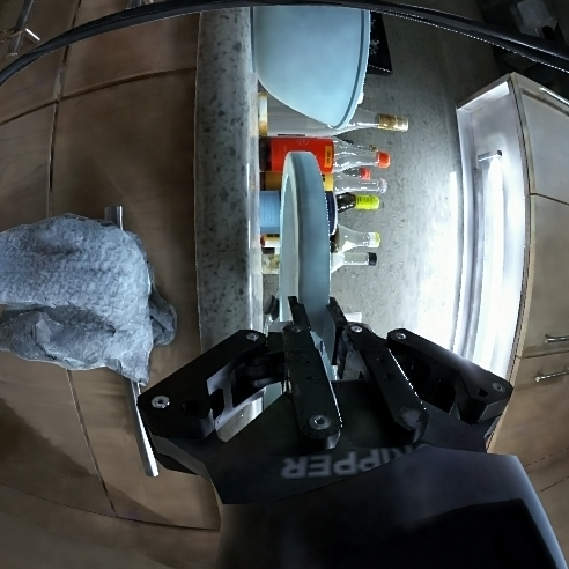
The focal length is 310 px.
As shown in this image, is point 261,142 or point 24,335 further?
point 261,142

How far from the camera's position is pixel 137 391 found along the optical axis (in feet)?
0.608

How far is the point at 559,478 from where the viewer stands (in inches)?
22.41

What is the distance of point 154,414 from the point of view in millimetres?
75

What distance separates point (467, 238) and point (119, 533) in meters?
1.014

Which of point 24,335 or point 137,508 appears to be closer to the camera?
point 24,335

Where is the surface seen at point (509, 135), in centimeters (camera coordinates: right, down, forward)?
(58.7, -39.8, 60.0)

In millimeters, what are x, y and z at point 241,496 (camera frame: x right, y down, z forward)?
(-9, 48, 58)

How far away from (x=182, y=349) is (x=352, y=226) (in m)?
0.645

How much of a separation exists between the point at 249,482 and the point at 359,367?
0.058 metres

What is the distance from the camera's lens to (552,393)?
1.923 feet

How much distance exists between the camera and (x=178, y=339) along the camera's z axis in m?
0.213

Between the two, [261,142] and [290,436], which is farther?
[261,142]

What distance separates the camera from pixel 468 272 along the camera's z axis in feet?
2.671

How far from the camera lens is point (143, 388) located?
0.709 feet

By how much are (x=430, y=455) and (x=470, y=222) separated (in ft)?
3.083

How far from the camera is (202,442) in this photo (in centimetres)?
7.8
